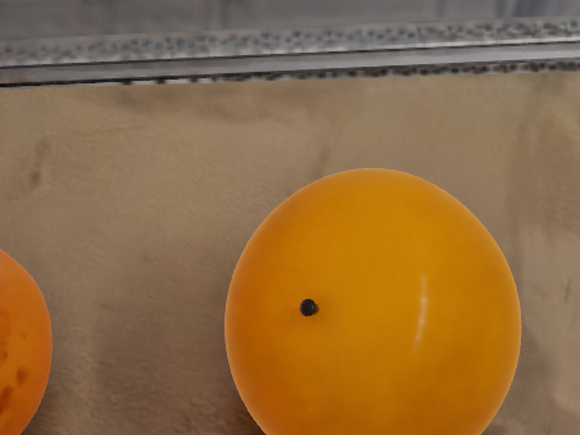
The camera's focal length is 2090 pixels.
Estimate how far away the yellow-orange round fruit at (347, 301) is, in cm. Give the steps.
Real size ≈ 7.3 cm
Endpoints: (225, 301), (519, 301)
Size in pixels = 519 − 225 = 294 px
Depth = focal length × real size / size in pixels = 2090 × 7.3 / 294 = 51.9 cm
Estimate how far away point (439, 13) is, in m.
0.72
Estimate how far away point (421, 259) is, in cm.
50.4
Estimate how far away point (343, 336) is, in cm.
49.9
